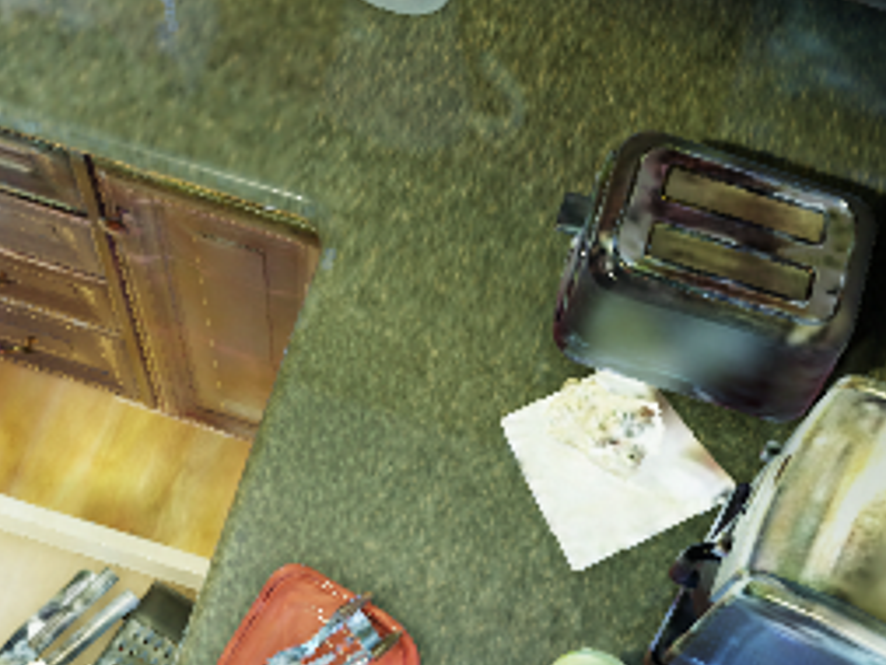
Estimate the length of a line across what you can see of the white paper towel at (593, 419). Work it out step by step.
True span ≈ 11.0 cm
Endpoints: (553, 399), (661, 453)
Apparent span = sqrt((661 - 553)^2 + (453 - 399)^2) = 121 px
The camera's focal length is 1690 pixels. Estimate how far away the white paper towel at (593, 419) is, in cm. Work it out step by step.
Depth = focal length * true span / apparent span = 1690 * 11.0 / 121 = 153.6 cm
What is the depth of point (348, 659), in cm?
141.6
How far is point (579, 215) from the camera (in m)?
1.48
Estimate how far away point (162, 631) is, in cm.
155.8
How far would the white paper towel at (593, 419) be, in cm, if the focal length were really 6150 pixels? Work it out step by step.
Depth = focal length * true span / apparent span = 6150 * 11.0 / 121 = 559.1 cm
